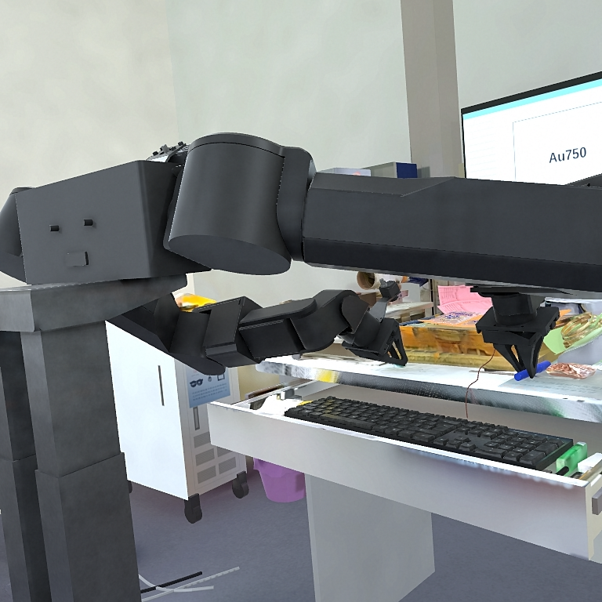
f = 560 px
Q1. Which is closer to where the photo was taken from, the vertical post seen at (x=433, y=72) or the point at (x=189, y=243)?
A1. the point at (x=189, y=243)

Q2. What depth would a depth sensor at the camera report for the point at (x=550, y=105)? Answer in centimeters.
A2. approx. 109.9 centimeters

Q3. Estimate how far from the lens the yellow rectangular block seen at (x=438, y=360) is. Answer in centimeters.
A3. approx. 99.8 centimeters

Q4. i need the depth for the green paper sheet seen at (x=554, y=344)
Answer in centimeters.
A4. approx. 93.3 centimeters

